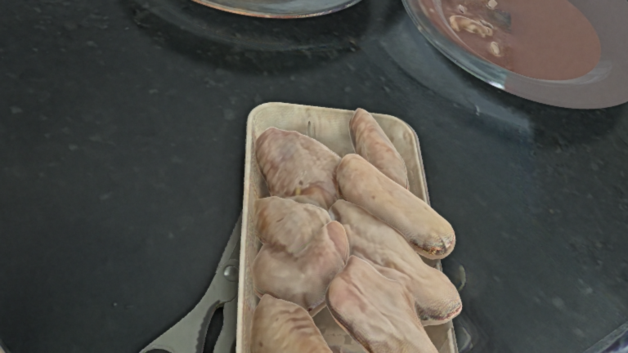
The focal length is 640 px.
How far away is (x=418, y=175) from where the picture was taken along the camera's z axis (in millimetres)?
410

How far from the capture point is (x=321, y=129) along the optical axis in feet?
1.424

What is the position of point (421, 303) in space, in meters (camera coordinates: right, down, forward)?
(0.056, 0.066, 0.329)

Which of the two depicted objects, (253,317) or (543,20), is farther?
(543,20)

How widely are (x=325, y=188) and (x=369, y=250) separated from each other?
4.8 cm

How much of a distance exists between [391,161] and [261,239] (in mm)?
96

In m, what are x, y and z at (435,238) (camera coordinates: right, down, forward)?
(0.069, 0.035, 0.360)

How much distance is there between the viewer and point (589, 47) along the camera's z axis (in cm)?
55.8

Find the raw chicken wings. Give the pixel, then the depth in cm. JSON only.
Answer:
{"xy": [415, 296], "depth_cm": 32.8}

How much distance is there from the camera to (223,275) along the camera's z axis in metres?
0.354

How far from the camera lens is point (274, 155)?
39.1 cm

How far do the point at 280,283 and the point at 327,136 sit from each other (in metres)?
0.135

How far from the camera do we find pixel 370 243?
1.130 ft

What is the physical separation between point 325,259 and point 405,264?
4.5cm

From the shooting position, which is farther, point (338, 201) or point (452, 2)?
point (452, 2)

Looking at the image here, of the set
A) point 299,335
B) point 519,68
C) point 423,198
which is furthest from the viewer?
point 519,68

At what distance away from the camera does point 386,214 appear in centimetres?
36.0

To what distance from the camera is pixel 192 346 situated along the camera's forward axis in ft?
1.069
